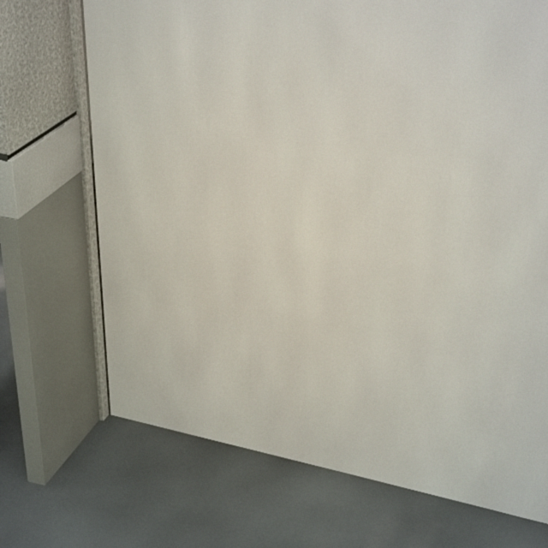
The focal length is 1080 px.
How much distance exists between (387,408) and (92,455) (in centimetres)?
68.4

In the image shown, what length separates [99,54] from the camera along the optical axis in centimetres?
216.9

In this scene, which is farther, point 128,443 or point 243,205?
point 128,443

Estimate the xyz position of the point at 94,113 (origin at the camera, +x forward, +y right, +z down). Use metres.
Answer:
(2.235, -0.371, -0.332)

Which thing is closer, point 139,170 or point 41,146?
point 41,146

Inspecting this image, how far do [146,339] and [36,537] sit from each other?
0.498 meters

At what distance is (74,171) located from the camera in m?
2.237

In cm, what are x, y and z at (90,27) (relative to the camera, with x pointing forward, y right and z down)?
(215.0, -36.5, -48.9)

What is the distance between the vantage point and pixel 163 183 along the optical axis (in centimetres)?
225.0

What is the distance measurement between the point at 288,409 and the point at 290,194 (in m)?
0.517

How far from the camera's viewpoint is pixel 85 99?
221.6 centimetres

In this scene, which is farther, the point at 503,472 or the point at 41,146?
the point at 503,472

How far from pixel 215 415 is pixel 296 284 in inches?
16.71

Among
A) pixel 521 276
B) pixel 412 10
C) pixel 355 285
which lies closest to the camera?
pixel 412 10

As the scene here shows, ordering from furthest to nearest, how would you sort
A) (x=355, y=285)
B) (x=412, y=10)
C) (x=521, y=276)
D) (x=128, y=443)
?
(x=128, y=443), (x=355, y=285), (x=521, y=276), (x=412, y=10)

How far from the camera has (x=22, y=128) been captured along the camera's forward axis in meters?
2.025

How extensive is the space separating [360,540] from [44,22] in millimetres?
1202

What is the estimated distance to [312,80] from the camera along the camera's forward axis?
2.029m

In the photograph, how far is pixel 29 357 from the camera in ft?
7.225

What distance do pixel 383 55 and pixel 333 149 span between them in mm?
213

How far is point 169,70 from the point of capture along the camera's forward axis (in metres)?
2.129

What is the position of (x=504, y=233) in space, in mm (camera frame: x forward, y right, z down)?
(2022, 431, -76)

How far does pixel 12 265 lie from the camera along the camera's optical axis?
2109 mm
